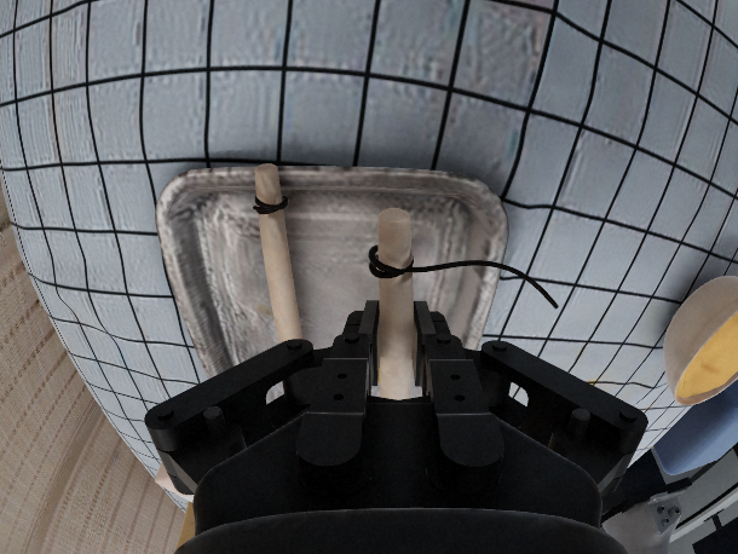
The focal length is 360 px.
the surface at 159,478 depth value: 27.4 cm.
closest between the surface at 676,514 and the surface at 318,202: The surface at 318,202.
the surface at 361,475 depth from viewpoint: 6.1 cm.
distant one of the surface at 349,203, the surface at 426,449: The surface at 349,203.
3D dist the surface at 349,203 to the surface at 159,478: 32.2 cm.
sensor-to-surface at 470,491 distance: 5.5 cm.
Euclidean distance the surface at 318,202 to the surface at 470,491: 15.2 cm.
